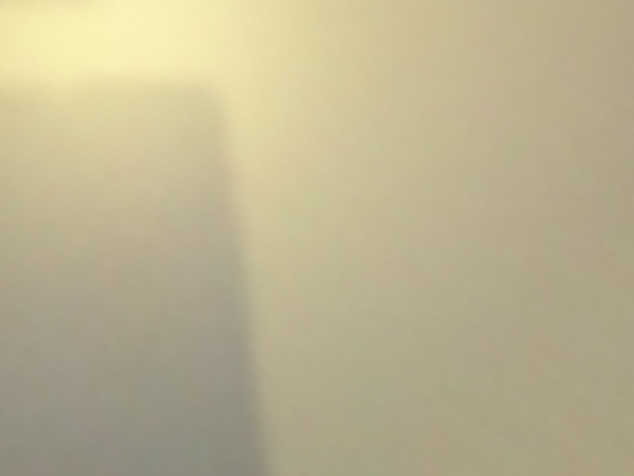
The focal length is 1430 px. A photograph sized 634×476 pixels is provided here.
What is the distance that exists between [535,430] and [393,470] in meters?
0.025

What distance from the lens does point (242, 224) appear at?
0.246m

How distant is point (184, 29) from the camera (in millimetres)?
250

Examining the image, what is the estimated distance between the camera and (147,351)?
0.243m

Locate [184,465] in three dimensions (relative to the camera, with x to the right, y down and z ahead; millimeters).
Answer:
(-22, 38, 240)

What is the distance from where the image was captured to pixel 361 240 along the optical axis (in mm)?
245

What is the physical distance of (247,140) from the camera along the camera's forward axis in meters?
0.248

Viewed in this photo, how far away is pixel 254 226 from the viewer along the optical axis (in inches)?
9.67

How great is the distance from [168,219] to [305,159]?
2.6 centimetres

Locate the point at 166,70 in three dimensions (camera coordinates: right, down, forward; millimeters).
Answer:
(-26, -29, 249)

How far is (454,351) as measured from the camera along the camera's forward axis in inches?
9.53

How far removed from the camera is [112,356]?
0.797 ft

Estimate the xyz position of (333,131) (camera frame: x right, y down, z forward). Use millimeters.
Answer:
(3, -18, 247)

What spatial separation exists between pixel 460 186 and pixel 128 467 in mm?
74

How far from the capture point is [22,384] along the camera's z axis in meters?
0.243

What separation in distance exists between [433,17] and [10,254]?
0.084 metres
